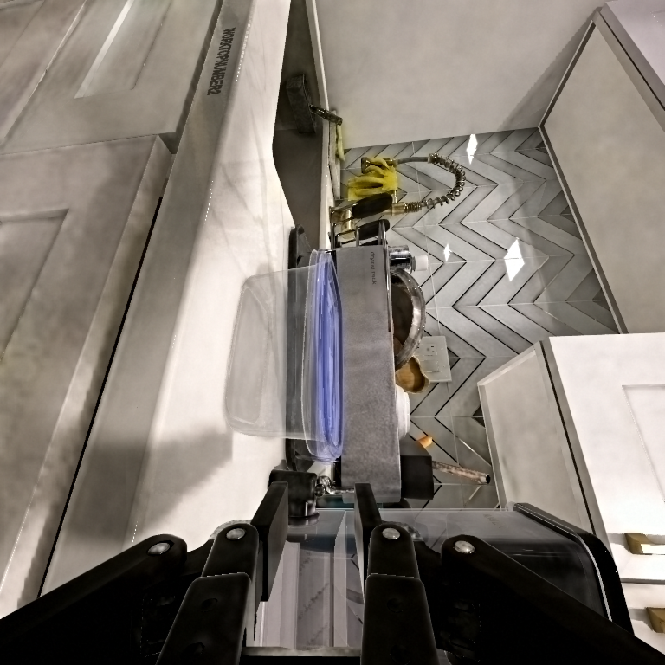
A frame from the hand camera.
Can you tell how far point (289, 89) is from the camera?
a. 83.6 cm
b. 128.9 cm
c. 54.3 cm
a.
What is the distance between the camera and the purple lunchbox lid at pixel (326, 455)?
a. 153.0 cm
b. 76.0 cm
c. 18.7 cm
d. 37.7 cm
c.
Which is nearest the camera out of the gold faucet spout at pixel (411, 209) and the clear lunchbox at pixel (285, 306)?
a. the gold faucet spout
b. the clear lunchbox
b.
